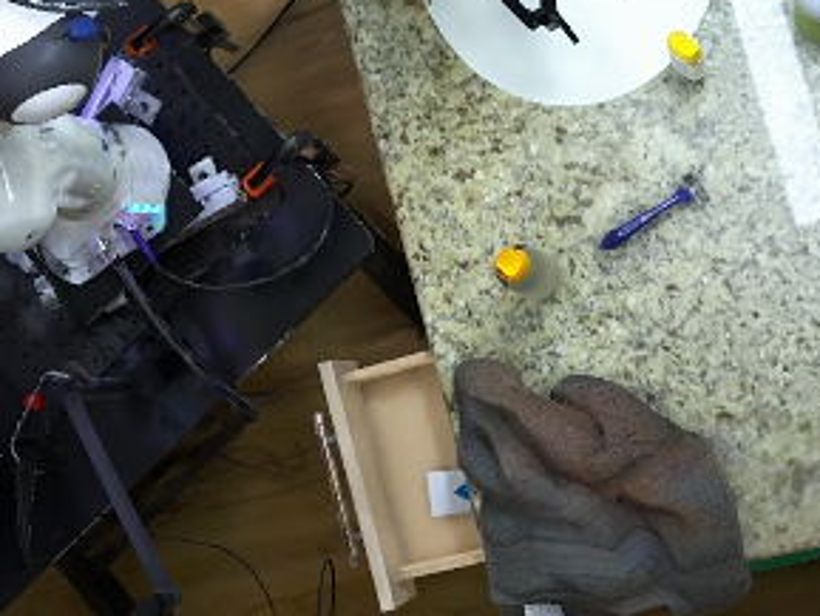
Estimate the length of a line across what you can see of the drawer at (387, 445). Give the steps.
Physical size ≈ 26.3 cm
Opposite edges: (367, 366), (421, 575)
Size in pixels = √((421 − 367)² + (575 − 366)²) = 216 px
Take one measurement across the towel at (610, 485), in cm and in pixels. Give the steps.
Physical size ≈ 26.4 cm
Opposite edges: (482, 517), (717, 459)
Size in pixels = √((717 − 482)² + (517 − 459)²) = 242 px
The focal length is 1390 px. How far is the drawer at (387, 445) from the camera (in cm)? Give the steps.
Depth = focal length × physical size ÷ size in pixels = 1390 × 26.3 ÷ 216 = 169.2 cm
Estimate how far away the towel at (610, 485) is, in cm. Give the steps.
Depth = focal length × physical size ÷ size in pixels = 1390 × 26.4 ÷ 242 = 151.6 cm
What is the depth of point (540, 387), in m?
1.569
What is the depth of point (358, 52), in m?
1.647
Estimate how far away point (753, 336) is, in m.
1.494
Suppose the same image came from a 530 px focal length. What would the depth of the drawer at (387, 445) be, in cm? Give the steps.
Depth = focal length × physical size ÷ size in pixels = 530 × 26.3 ÷ 216 = 64.5 cm
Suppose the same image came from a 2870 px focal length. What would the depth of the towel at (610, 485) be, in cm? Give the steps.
Depth = focal length × physical size ÷ size in pixels = 2870 × 26.4 ÷ 242 = 313.1 cm
